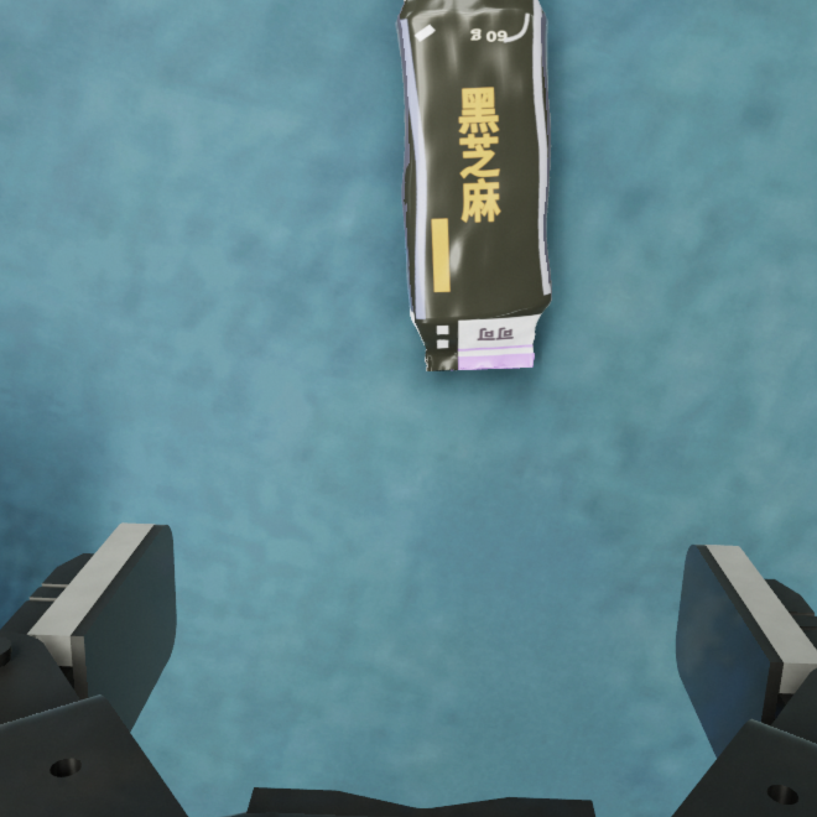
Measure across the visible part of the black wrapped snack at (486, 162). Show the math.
Real size ≈ 5.2 cm
Endpoints: (403, 165), (550, 160)
Apparent size = √((550 − 403)² + (165 − 160)²) = 147 px
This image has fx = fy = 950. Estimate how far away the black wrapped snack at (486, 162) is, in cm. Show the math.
Depth = focal length × real size ÷ apparent size = 950 × 5.2 ÷ 147 = 33.6 cm
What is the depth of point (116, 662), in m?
0.12
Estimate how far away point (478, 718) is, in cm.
44.7
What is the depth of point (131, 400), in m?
0.40
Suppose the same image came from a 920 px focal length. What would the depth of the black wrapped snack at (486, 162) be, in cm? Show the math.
Depth = focal length × real size ÷ apparent size = 920 × 5.2 ÷ 147 = 32.5 cm
